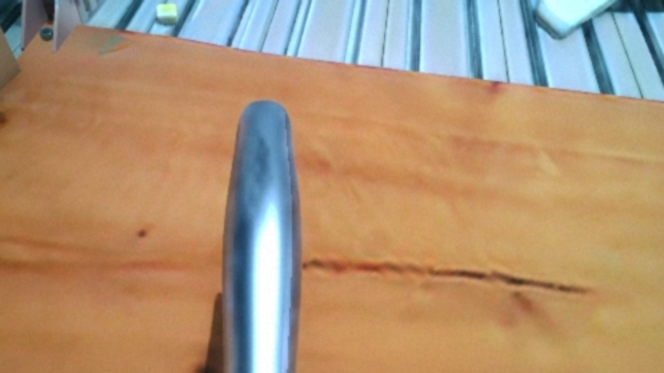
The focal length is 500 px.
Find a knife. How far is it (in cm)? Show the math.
Position in the image: (271, 176)
Opposite edges: (223, 289), (301, 289)
Size in pixels = 301 − 223 = 78 px
Real size ≈ 2.0 cm
Distance from the camera = focal length × real size ÷ size in pixels = 500 × 2.0 ÷ 78 = 12.8 cm
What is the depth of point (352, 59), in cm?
39.2
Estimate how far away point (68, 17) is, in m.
0.38
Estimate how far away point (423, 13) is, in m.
0.41
